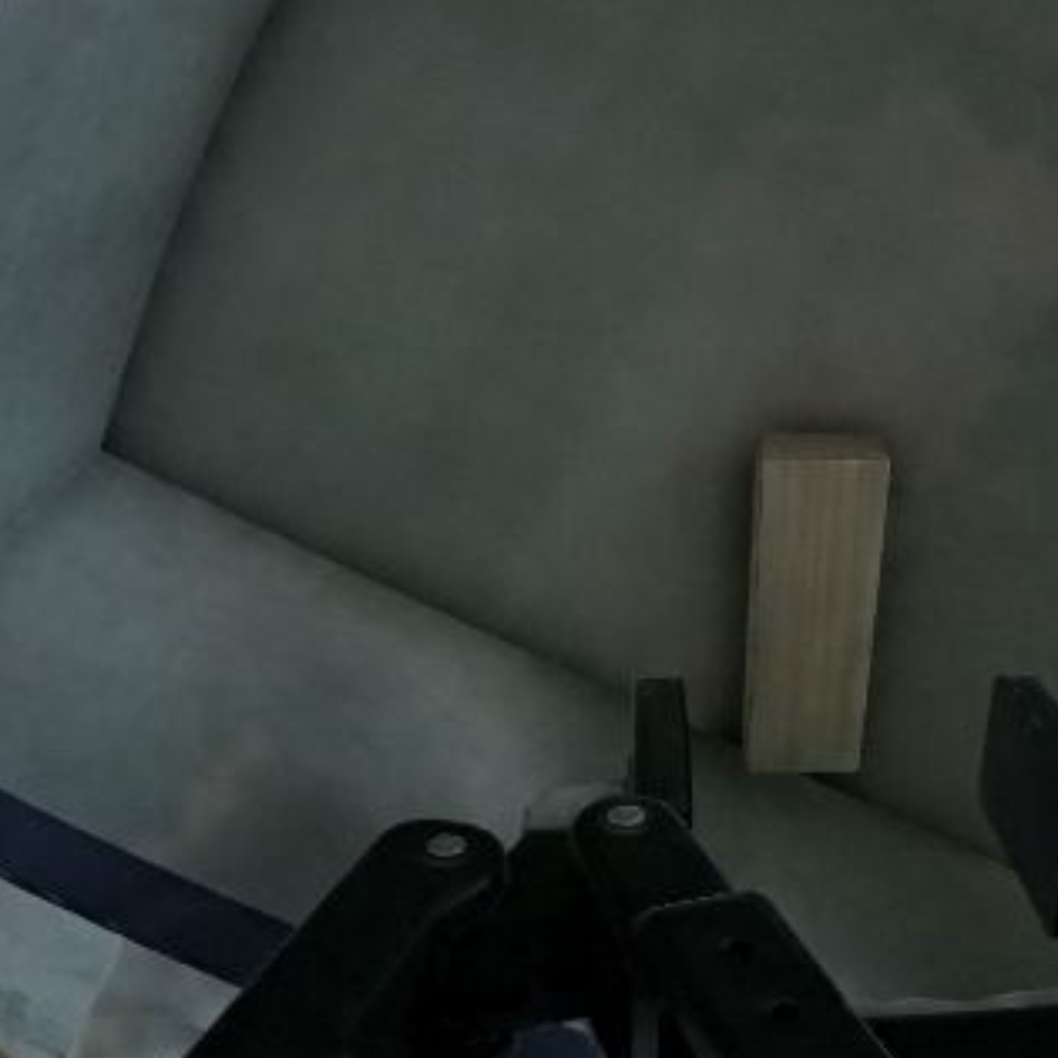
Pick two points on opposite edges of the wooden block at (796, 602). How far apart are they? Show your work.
True span ≈ 2.6 cm
Edge pixels: (749, 600), (876, 606)
Apparent span = √((876 − 749)² + (606 − 600)²) = 127 px
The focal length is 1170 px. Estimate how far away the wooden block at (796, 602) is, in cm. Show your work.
Distance = focal length × true span / apparent span = 1170 × 2.6 / 127 = 24.0 cm
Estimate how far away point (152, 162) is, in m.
0.177
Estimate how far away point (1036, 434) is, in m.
0.235
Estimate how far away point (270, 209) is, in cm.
20.6
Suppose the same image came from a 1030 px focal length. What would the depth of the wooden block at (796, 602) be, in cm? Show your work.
Distance = focal length × true span / apparent span = 1030 × 2.6 / 127 = 21.1 cm
